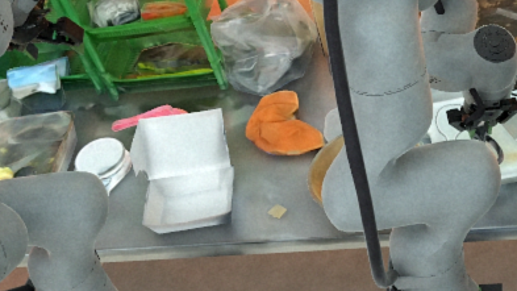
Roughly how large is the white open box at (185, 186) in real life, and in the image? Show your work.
True size ≈ 23.2 cm
Edges: (174, 114), (192, 229)
Size in pixels = √((192 - 174)² + (229 - 114)²) = 116 px
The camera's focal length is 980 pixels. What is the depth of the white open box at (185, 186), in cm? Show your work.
Distance from the camera = focal length × true size / size in pixels = 980 × 23.2 / 116 = 196.0 cm
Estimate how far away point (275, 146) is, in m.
2.027
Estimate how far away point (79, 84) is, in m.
2.324
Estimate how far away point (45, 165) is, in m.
2.172
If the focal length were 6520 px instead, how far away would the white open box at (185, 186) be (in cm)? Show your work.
Distance from the camera = focal length × true size / size in pixels = 6520 × 23.2 / 116 = 1304.0 cm
